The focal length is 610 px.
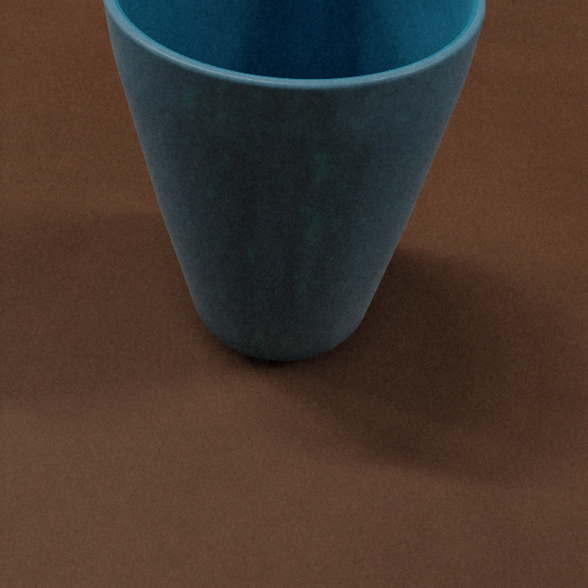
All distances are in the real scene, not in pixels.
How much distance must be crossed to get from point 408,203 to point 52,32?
23.8 centimetres

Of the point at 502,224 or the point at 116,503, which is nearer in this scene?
the point at 116,503

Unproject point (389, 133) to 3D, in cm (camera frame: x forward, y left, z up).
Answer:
(11.4, -1.8, 3.0)

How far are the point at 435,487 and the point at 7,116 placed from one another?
0.737 ft

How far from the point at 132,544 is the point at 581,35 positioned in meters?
0.324

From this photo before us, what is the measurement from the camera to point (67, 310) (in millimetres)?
198

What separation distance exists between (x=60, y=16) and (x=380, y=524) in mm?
287

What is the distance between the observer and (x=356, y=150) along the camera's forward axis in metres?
0.115

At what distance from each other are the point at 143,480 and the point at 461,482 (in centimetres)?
8.7

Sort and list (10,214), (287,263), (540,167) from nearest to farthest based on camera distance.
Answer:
(287,263), (10,214), (540,167)

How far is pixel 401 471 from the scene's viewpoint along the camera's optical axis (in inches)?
6.68

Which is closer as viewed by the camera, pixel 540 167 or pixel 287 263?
pixel 287 263

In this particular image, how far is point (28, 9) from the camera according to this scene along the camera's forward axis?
1.021ft

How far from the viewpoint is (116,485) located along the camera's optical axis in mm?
164

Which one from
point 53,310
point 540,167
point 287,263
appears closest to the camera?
point 287,263

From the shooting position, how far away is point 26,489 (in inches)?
6.38

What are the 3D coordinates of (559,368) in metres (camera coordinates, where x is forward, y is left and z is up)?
(0.193, -0.084, -0.024)

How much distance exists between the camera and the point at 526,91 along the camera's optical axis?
0.287 m

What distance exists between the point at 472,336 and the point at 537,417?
0.032 metres

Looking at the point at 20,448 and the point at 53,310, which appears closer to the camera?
the point at 20,448

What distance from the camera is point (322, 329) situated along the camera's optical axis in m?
0.175

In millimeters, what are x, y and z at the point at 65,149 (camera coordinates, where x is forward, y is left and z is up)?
(246, 93, 59)

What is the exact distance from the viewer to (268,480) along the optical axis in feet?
0.546
